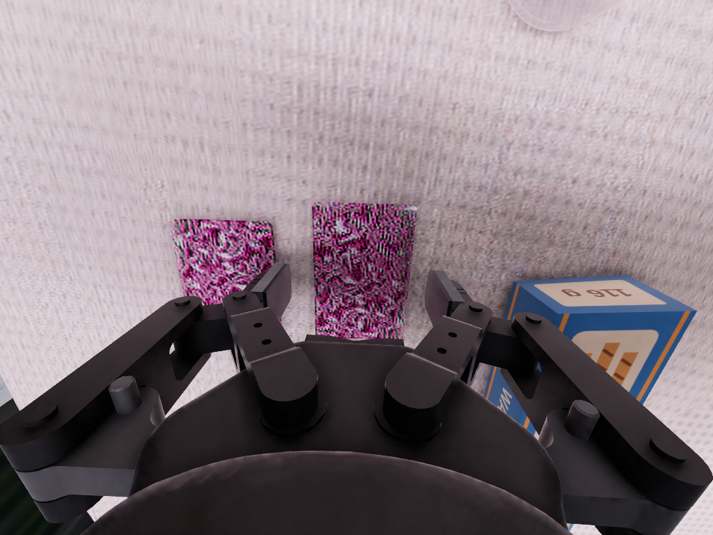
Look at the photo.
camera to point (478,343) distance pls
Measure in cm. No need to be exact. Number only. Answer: 9
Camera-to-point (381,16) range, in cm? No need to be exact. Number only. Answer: 12
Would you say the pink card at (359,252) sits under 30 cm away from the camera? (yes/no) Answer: Yes.
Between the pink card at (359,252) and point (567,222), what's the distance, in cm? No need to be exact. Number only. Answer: 12
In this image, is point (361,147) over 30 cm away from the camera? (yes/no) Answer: No.
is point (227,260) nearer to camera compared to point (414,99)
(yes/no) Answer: No.
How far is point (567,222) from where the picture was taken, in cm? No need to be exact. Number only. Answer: 16
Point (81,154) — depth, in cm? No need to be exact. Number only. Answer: 15
